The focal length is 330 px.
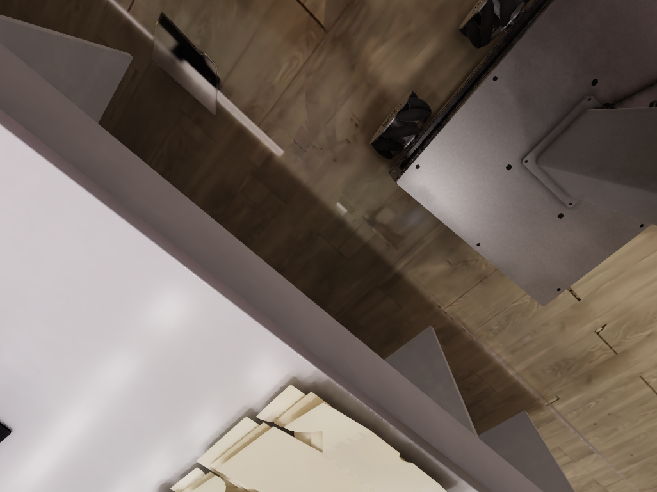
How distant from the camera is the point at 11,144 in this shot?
1.026ft

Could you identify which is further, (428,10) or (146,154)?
(146,154)

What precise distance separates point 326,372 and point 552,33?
0.802 metres

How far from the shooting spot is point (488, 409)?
148.8cm

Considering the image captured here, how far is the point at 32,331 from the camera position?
392 mm

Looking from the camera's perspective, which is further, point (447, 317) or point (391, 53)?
point (447, 317)

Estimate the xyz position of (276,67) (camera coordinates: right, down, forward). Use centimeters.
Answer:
(-16.3, -54.6, 104.9)

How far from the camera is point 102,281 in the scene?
36.1cm

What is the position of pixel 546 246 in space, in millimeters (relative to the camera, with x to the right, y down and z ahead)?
(558, 6, 865)

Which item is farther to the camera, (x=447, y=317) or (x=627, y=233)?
(x=447, y=317)

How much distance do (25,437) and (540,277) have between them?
44.66 inches

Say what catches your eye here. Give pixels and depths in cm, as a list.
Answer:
- loose box blank (212,452): 43.0 cm
- cream box blank (305,478): 42.8 cm

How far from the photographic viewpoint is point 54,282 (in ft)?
1.196

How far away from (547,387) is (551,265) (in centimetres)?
86.9

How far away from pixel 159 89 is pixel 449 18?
0.905m

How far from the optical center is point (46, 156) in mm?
319

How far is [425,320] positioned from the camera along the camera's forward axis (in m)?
1.338

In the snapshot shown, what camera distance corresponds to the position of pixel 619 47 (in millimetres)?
714
